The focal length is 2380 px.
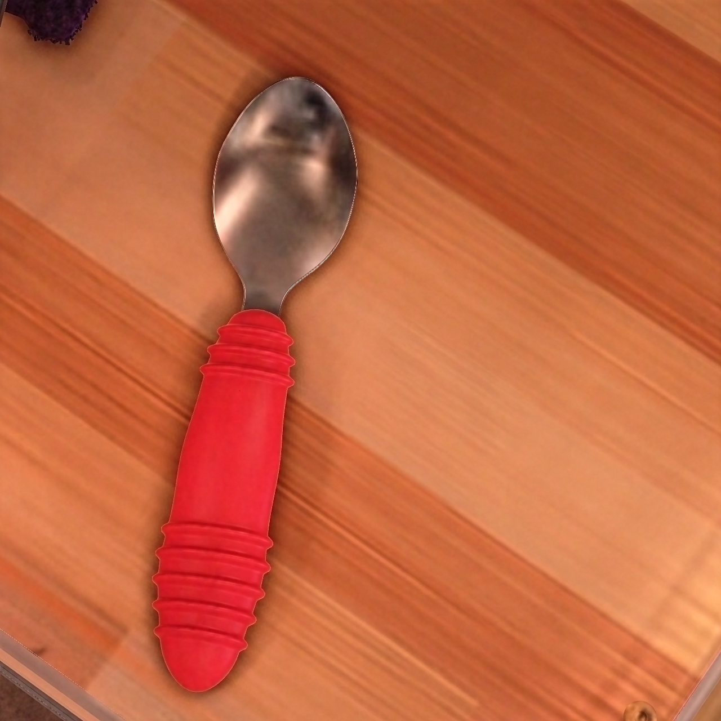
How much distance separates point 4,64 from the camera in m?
0.538

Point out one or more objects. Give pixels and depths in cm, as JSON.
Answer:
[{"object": "spoon", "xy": [210, 550], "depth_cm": 48.5}]

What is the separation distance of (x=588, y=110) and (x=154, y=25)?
0.329ft

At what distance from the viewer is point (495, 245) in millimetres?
522

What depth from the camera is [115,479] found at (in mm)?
506

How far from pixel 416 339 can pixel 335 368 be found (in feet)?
0.061

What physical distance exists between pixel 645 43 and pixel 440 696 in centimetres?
15.6

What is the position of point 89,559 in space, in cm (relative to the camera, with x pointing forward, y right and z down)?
(50.1, -5.7, 4.2)

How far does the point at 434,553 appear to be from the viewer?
0.500 metres

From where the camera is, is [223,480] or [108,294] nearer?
[223,480]

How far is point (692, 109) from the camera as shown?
531mm

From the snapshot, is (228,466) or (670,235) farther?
(670,235)

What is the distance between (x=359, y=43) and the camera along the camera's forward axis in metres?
0.538

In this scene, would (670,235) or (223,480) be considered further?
(670,235)

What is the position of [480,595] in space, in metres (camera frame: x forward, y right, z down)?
(0.497, 0.025, 0.049)

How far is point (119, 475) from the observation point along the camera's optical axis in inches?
19.95

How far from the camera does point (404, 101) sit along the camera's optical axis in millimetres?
533

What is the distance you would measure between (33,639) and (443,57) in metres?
0.159
